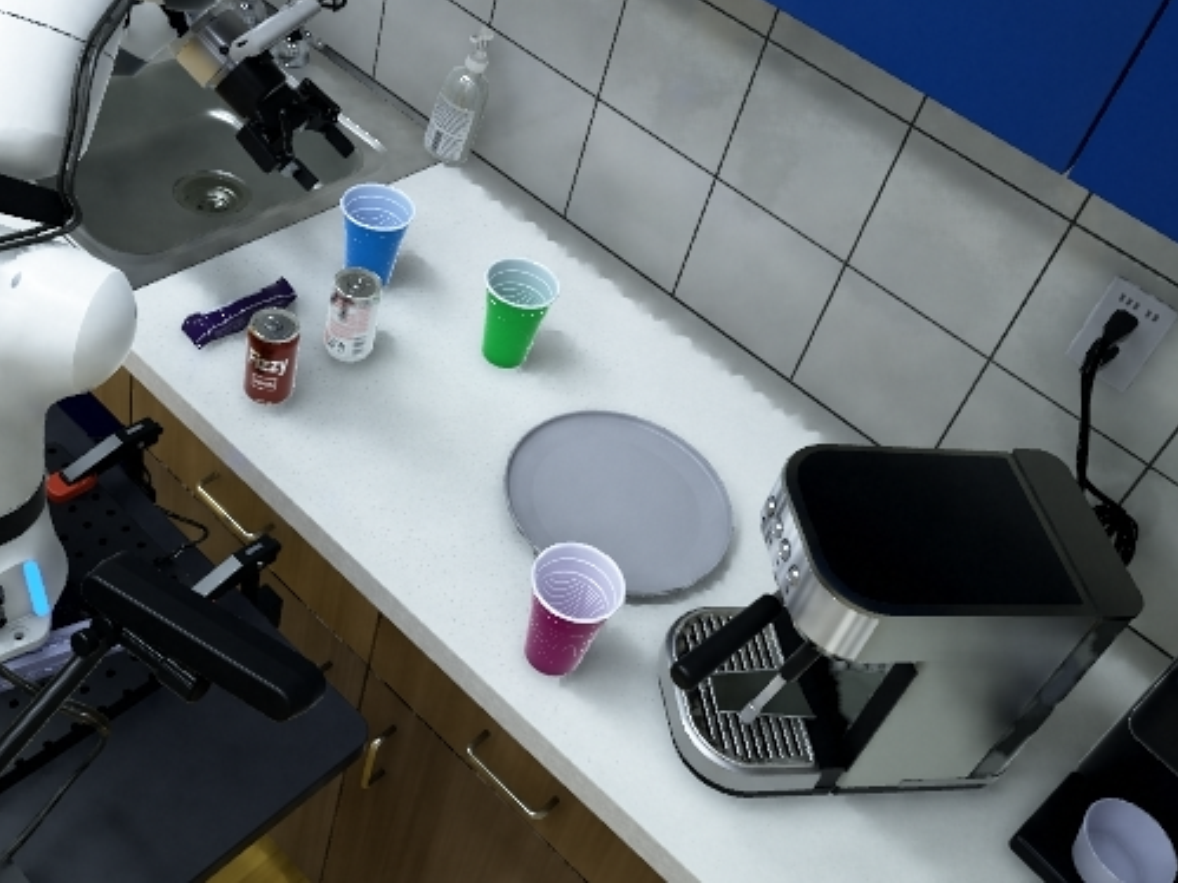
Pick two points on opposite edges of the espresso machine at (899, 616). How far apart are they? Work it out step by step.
Actual span ≈ 43.6 cm
Edges: (670, 625), (1142, 608)
Span in pixels = √((1142 - 670)² + (625 - 608)²) = 472 px
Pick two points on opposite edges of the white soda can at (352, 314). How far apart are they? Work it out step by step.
Actual span ≈ 11.1 cm
Edges: (346, 360), (360, 267)
Span in pixels = √((360 - 346)² + (360 - 267)²) = 94 px
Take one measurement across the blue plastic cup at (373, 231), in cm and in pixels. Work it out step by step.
Actual span ≈ 7.2 cm
Edges: (345, 220), (401, 242)
Span in pixels = √((401 - 345)² + (242 - 220)²) = 60 px
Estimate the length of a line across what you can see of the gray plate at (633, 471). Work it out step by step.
Actual span ≈ 26.3 cm
Edges: (512, 449), (726, 548)
Span in pixels = √((726 - 512)² + (548 - 449)²) = 236 px
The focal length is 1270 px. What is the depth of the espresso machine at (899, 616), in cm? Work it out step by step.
Distance = focal length · actual span / span in pixels = 1270 · 43.6 / 472 = 117.3 cm
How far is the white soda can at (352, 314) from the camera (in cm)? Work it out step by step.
Distance = focal length · actual span / span in pixels = 1270 · 11.1 / 94 = 150.0 cm
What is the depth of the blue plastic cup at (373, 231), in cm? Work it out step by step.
Distance = focal length · actual span / span in pixels = 1270 · 7.2 / 60 = 152.4 cm
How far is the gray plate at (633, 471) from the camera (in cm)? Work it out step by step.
Distance = focal length · actual span / span in pixels = 1270 · 26.3 / 236 = 141.5 cm
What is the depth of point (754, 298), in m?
1.652
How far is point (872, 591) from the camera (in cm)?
103.1
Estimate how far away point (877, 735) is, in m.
1.150
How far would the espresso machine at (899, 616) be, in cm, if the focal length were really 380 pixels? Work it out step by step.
Distance = focal length · actual span / span in pixels = 380 · 43.6 / 472 = 35.1 cm
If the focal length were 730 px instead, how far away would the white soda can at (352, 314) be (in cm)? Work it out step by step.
Distance = focal length · actual span / span in pixels = 730 · 11.1 / 94 = 86.2 cm
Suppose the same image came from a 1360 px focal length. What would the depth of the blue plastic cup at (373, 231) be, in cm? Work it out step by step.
Distance = focal length · actual span / span in pixels = 1360 · 7.2 / 60 = 163.2 cm
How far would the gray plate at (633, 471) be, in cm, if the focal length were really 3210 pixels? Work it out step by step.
Distance = focal length · actual span / span in pixels = 3210 · 26.3 / 236 = 357.7 cm
